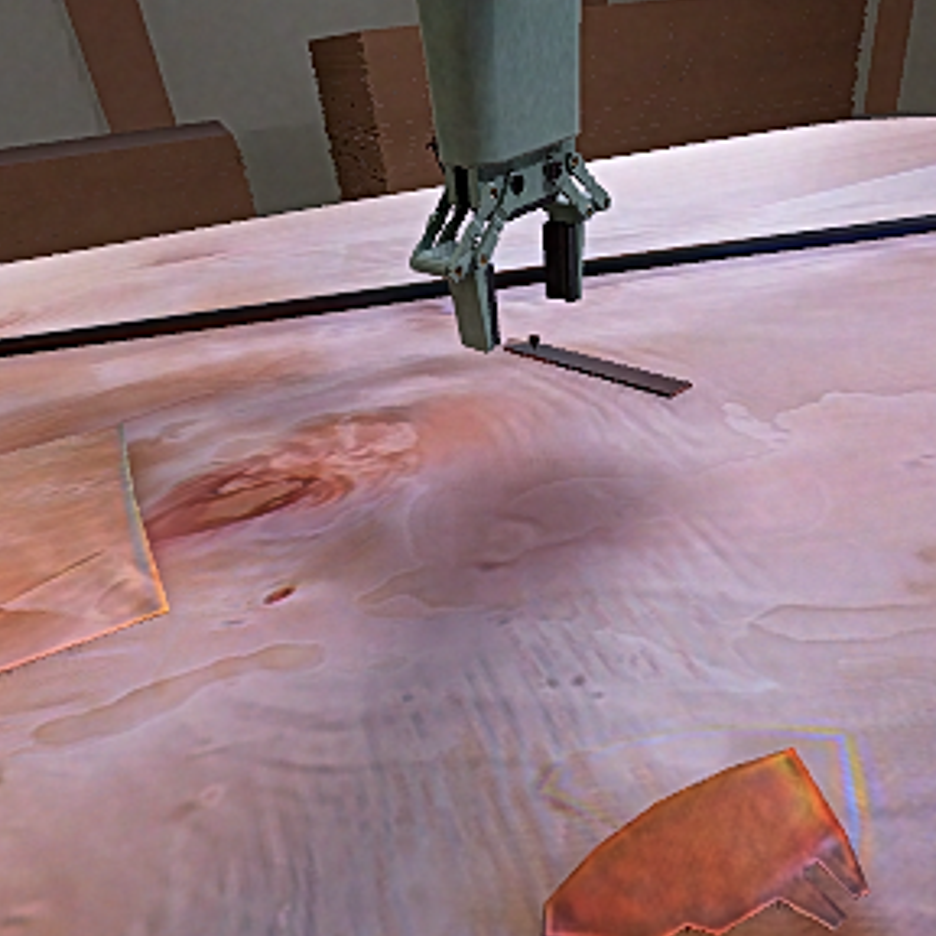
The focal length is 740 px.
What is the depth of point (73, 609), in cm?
33.4
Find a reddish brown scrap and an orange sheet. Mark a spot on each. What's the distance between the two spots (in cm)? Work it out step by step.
Reddish brown scrap: at (638, 898), depth: about 21.9 cm
Orange sheet: at (76, 557), depth: about 36.5 cm
Gap in the image plane: about 27.2 cm
Depth gap = 36.5 - 21.9 = 14.6 cm
Straight-line distance = sqrt(gap in the image plane^2 + depth gap^2) = sqrt(27.2^2 + 14.6^2) = 30.9 cm
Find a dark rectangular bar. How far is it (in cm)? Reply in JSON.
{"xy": [560, 359], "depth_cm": 52.3}
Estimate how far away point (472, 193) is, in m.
0.39
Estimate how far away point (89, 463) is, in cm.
44.6
